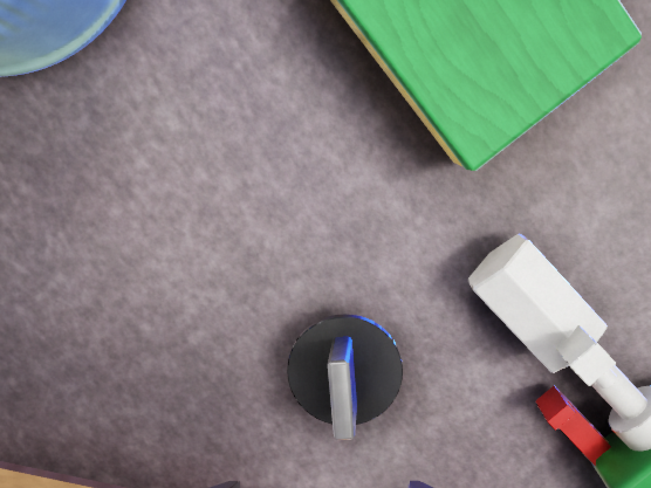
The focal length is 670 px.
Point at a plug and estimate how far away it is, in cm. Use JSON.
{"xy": [360, 375], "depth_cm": 17.2}
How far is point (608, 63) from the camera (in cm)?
14.1
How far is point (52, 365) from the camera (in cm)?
18.5
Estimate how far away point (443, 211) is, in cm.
17.5
